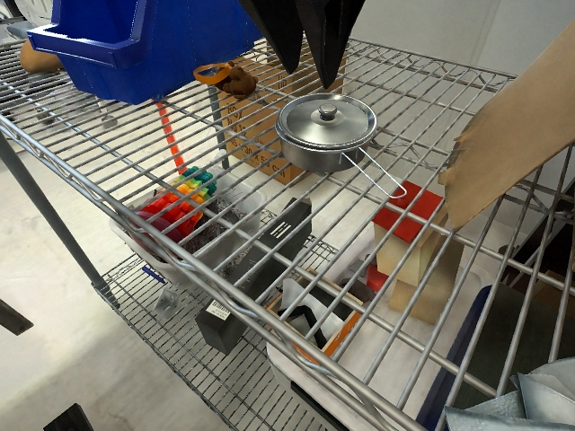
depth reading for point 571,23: 374 millimeters.
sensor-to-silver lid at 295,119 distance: 321 millimeters.
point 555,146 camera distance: 177 millimeters.
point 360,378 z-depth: 572 millimeters.
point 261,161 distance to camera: 1451 millimeters.
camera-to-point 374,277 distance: 700 millimeters.
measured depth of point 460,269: 740 millimeters.
